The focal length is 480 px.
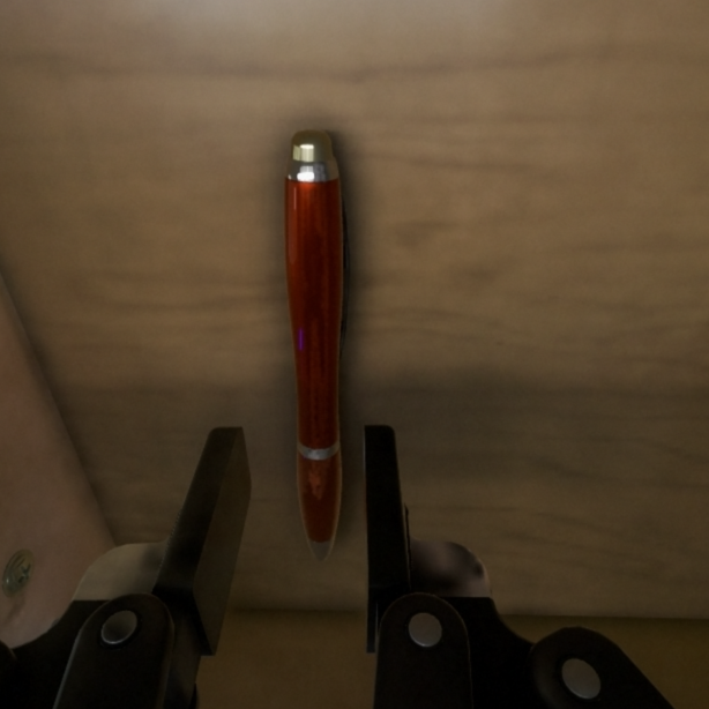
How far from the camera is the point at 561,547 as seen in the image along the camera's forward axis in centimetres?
17.3

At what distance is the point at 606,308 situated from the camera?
0.396 ft

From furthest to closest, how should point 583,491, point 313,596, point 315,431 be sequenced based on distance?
point 313,596, point 583,491, point 315,431

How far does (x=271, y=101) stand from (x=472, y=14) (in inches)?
1.61

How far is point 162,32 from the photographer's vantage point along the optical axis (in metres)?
0.09

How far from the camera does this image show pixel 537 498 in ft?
0.52

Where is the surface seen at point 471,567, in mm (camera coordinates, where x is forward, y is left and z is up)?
(77, -19, -34)

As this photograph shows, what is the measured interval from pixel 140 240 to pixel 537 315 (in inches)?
3.87

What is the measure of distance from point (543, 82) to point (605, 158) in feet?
0.07

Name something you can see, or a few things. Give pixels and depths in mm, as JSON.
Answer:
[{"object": "red pen", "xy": [306, 244], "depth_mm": 99}]

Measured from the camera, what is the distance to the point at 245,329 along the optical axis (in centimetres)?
12.6

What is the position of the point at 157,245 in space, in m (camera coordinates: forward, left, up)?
(0.114, 0.046, 0.026)

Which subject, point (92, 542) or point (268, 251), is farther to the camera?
point (92, 542)

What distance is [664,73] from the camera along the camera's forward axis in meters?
0.09

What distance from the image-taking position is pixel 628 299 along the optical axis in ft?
0.39

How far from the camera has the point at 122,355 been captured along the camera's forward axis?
5.17 inches

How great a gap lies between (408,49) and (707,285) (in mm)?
89

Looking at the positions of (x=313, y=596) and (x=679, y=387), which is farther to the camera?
(x=313, y=596)
